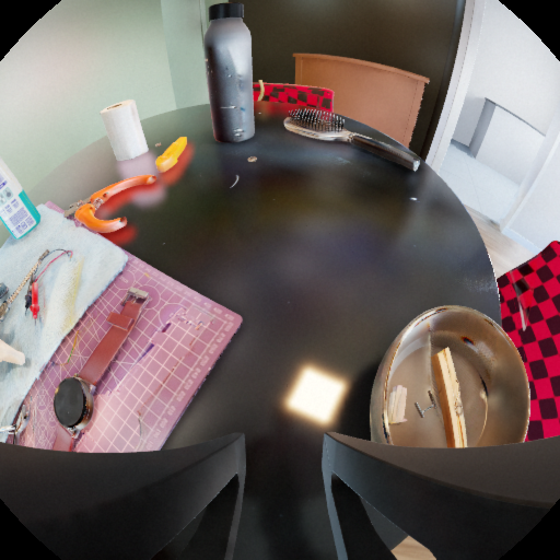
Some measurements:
nearest to tool tip (the black flask at (226,113) vs the burgundy strap round watch at (68,409)): The burgundy strap round watch
gripper move toward point (362,352): Right 5.5 cm; up 1.5 cm; forward 9.0 cm
measured fingertip distance to point (45,235): 38.1 cm
fingertip plane to point (174,203): 16.9 cm
point (174,203) left or right of hand: Left
point (174,203) offset above or below gripper aim (wrist camera): Up 16.0 cm
